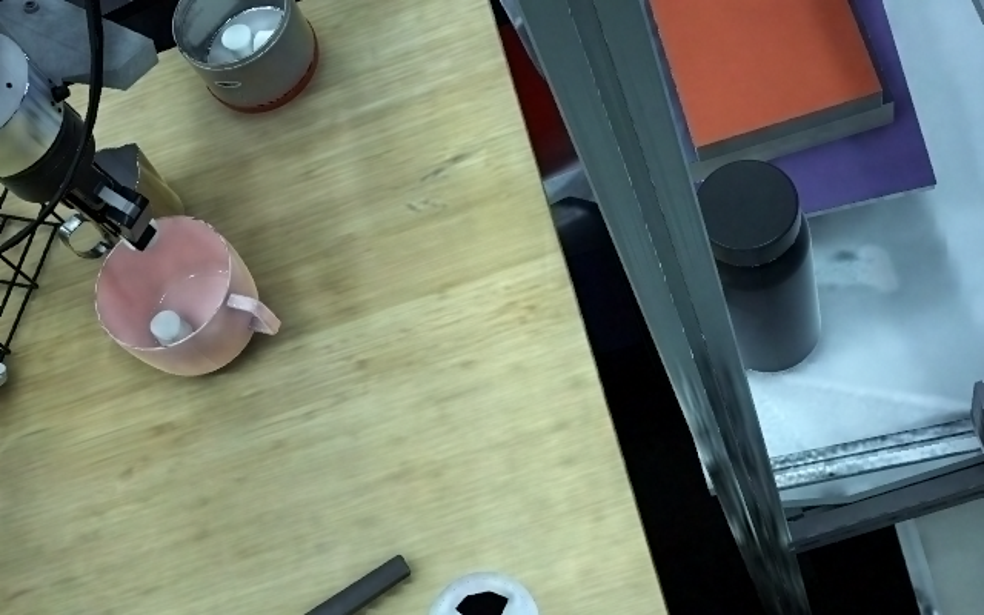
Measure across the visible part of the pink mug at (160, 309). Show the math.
Physical size ~ 12.9 cm
Opposite edges: (114, 339), (241, 259)
Apparent size = sqrt((241 - 114)**2 + (339 - 259)**2) = 150 px
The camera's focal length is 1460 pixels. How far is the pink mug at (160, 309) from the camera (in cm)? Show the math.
Depth = focal length * physical size / apparent size = 1460 * 12.9 / 150 = 125.6 cm
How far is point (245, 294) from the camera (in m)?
1.24
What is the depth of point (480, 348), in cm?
122.9
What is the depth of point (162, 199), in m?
1.32
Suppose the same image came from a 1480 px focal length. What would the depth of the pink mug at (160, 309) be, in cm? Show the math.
Depth = focal length * physical size / apparent size = 1480 * 12.9 / 150 = 127.3 cm
